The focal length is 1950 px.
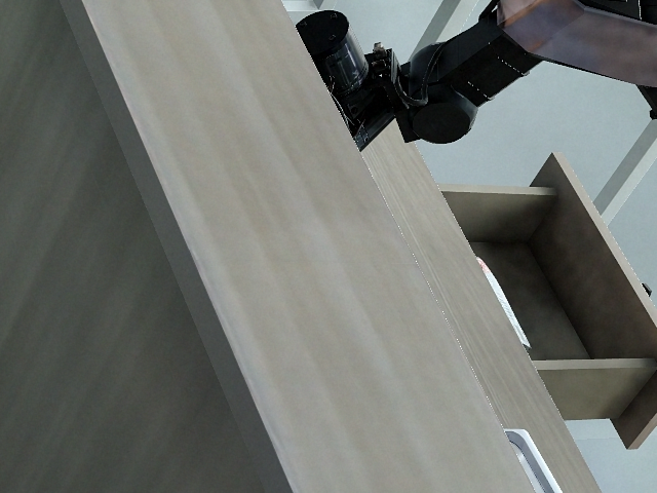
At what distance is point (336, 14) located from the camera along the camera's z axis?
66.27 inches

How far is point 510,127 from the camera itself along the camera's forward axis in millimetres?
3526

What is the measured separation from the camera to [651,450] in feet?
10.03

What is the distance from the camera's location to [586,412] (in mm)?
2073

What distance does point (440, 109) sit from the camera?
168.5 centimetres

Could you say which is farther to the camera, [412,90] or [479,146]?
[479,146]

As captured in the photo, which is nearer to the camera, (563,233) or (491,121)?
(563,233)

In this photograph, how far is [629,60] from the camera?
1634mm

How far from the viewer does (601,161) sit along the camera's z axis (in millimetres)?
3573

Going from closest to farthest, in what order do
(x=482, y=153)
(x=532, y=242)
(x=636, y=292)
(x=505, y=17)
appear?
(x=505, y=17)
(x=636, y=292)
(x=532, y=242)
(x=482, y=153)

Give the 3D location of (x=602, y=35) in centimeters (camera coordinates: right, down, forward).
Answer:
(22.7, -17.5, 161.8)

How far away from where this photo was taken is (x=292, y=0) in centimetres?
346.5

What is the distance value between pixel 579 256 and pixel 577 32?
0.58 m

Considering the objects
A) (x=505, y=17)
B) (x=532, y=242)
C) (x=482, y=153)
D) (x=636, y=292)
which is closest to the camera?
(x=505, y=17)

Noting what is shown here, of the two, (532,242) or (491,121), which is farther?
(491,121)

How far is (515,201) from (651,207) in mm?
1410

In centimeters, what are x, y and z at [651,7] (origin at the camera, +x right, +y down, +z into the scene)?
(27.1, -20.0, 163.7)

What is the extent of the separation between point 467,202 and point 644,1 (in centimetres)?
53.8

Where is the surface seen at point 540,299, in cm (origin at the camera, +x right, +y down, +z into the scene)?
(23.7, 5.9, 218.5)

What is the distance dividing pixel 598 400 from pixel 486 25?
1.792 feet

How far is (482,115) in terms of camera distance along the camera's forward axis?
3.52 m

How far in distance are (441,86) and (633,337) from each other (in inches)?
20.52

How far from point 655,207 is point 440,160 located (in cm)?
44.4
